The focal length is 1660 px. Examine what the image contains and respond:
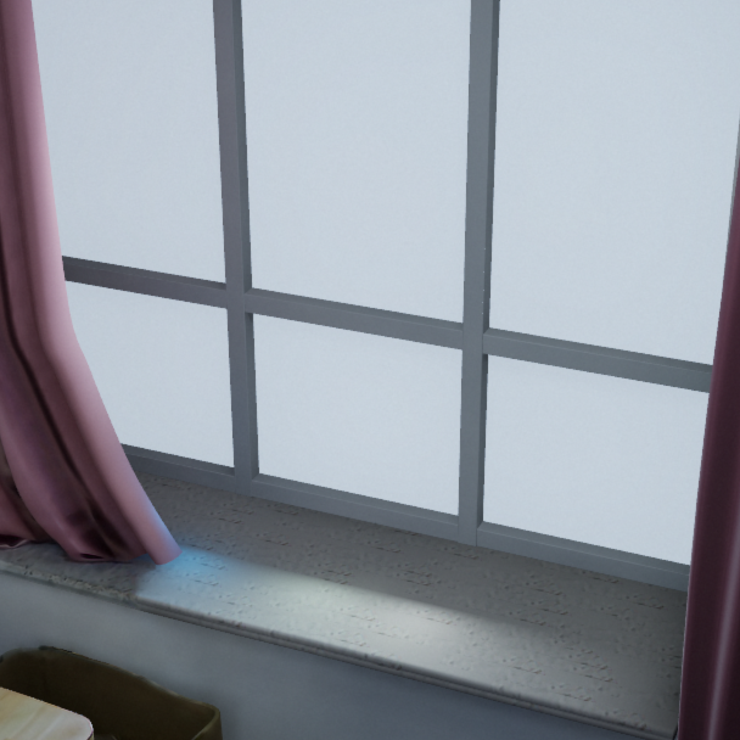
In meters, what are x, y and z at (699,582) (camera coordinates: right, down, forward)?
(0.618, 0.399, 3.125)

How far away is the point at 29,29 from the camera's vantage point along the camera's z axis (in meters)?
3.255

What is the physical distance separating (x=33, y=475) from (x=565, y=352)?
1.259 meters

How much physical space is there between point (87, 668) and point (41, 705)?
57.4cm

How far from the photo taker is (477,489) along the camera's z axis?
4018 mm

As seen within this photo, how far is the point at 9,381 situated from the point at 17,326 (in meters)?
0.172

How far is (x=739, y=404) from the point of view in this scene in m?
3.003

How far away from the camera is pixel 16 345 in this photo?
11.728ft

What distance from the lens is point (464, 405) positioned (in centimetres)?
393.4

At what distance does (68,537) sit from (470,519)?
0.974 m

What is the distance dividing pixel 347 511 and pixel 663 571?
813mm

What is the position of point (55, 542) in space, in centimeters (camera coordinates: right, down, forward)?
(-78.3, 42.9, 411.0)

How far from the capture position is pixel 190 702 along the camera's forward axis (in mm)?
3941

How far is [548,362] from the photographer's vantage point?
12.472ft

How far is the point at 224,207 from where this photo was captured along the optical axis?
3.974 meters

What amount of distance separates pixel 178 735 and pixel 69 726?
24.09 inches

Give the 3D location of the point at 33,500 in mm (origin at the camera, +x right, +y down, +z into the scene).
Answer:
(-796, 310, 3907)

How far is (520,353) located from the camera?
3821 mm
